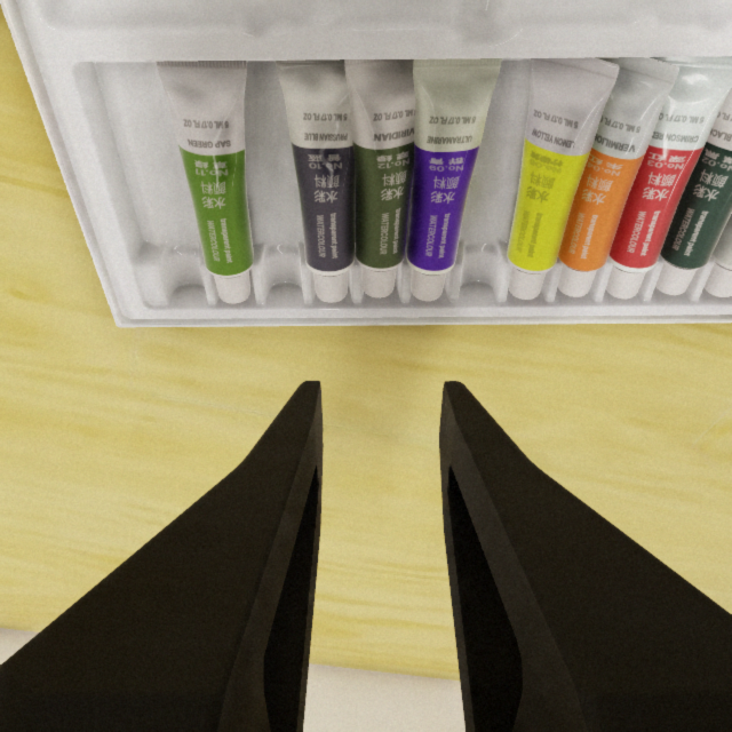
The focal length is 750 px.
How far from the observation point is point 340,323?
0.203 meters

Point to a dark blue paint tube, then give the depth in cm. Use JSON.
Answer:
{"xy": [310, 105], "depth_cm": 16.2}

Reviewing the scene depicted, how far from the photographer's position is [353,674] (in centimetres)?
42.6

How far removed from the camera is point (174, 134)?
0.173 m

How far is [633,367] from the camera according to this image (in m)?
0.239

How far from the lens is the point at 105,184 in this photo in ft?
0.564

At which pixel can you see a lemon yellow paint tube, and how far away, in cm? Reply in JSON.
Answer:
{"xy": [554, 110], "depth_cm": 16.1}

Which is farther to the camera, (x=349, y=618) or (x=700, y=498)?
(x=349, y=618)

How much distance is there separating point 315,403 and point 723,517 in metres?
0.251

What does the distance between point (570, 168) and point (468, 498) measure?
95 millimetres

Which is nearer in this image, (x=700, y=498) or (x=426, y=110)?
(x=426, y=110)

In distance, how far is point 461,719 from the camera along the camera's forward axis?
0.430 meters

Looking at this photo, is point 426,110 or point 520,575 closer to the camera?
point 520,575

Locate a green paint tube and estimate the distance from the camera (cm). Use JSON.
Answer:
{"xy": [211, 126], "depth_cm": 16.3}

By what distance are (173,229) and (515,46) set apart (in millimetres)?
95

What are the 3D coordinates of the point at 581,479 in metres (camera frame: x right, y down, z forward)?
(0.082, 0.043, 0.286)

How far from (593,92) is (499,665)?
114 millimetres

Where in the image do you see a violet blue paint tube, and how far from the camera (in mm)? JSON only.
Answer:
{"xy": [445, 157], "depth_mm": 166}

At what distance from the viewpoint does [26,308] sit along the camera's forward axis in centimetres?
21.8

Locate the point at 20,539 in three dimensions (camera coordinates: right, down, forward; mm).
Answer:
(-145, 73, 316)

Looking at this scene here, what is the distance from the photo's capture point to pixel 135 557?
2.97 inches
